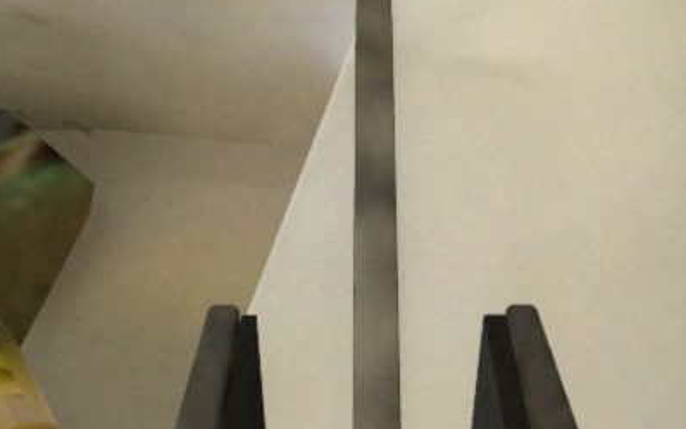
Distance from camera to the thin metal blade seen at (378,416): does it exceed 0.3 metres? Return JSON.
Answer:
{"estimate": false}
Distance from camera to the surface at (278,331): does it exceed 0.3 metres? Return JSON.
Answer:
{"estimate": false}
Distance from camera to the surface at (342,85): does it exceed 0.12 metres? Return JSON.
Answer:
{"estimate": true}
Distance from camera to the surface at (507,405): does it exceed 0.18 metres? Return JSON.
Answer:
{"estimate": false}
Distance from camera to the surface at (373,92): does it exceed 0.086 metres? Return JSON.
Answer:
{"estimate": true}
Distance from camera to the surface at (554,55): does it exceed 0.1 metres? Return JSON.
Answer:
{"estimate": true}
